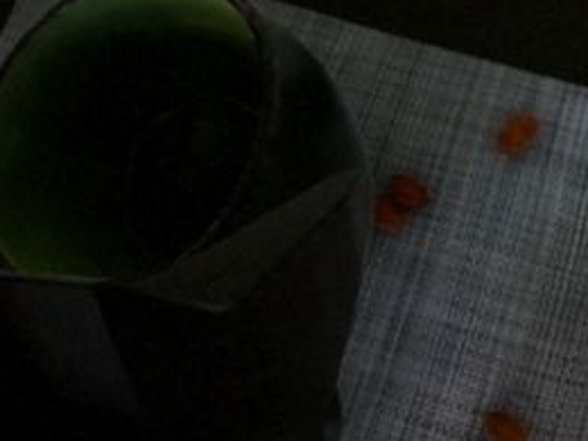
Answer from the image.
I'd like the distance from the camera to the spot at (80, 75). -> About 0.189 m.
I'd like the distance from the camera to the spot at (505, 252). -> About 0.216 m.
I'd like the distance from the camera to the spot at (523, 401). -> About 0.201 m.
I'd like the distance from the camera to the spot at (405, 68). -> About 0.246 m.
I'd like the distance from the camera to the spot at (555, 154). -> About 0.220 m.
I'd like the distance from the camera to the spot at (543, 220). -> About 0.215 m.
